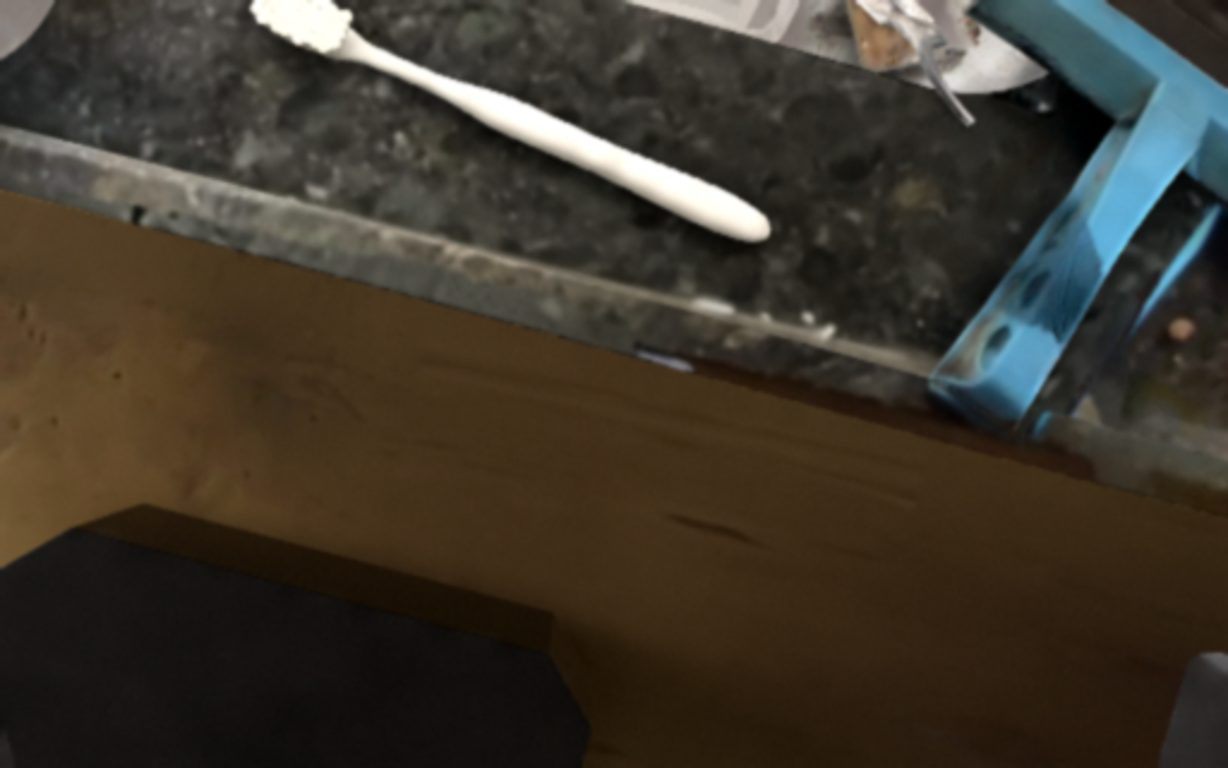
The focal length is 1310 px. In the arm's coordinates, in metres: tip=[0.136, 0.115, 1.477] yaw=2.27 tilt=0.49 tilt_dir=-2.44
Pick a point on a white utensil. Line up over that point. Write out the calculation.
White utensil: at (629, 169)
Where the gripper would land: (583, 377)
Offset right in the image ~ 0.014 m
Offset up in the image ~ 0.093 m
Image right, in the arm's axes = (cos(yaw), sin(yaw)) = (cos(2.27), sin(2.27)) = (-0.644, 0.765)
Image up, in the arm's axes = (-sin(yaw), cos(yaw)) = (-0.765, -0.644)
Move = offset right * image right + offset up * image up = 0.014 * (-0.644, 0.765) + 0.093 * (-0.765, -0.644) = (-0.080, -0.049) m
Target = tip + move = (0.136, 0.115) + (-0.080, -0.049) = (0.056, 0.066) m
Distance to move = sqrt((-0.080)**2 + (-0.049)**2) = 0.094 m
Lined up before the move (within 0.02 m)? 0.094 >= 0.02, so no
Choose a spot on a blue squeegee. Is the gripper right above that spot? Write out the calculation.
Blue squeegee: at (1157, 102)
Where the gripper would land: (583, 377)
Offset right in the image ~ 0.186 m
Offset up in the image ~ 0.114 m
Image right, in the arm's axes = (cos(yaw), sin(yaw)) = (cos(2.27), sin(2.27)) = (-0.644, 0.765)
Image up, in the arm's axes = (-sin(yaw), cos(yaw)) = (-0.765, -0.644)
Move = offset right * image right + offset up * image up = 0.186 * (-0.644, 0.765) + 0.114 * (-0.765, -0.644) = (-0.207, 0.069) m
Target = tip + move = (0.136, 0.115) + (-0.207, 0.069) = (-0.071, 0.184) m
Distance to move = sqrt((-0.207)**2 + 0.069**2) = 0.218 m
Lined up (within 0.02 m)? 0.218 >= 0.02, so no
